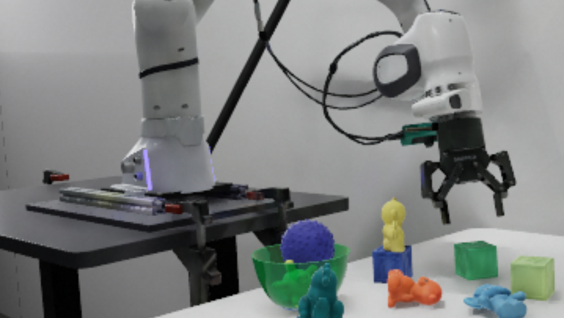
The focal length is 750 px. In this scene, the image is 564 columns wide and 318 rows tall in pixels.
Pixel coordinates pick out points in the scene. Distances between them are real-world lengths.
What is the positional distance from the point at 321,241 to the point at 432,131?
27.8cm

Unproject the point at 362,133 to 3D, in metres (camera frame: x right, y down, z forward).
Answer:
(0.208, -0.067, 1.953)

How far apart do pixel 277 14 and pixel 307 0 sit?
0.629ft

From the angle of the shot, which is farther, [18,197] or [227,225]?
[18,197]

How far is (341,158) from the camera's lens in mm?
2018

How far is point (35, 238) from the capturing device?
125.6cm

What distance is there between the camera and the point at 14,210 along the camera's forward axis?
5.240 feet

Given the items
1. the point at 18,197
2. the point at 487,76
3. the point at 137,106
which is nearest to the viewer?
the point at 487,76

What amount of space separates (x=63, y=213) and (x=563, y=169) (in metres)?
1.004

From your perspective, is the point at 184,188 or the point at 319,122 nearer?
the point at 184,188

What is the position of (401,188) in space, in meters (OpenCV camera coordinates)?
(0.298, 0.072, 1.871)

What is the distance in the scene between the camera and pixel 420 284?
1115mm

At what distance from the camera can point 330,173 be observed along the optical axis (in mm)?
2055

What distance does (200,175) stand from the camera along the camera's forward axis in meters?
1.428

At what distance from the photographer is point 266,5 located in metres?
2.186

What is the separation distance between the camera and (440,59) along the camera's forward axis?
3.885ft

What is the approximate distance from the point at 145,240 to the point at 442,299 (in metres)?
0.469
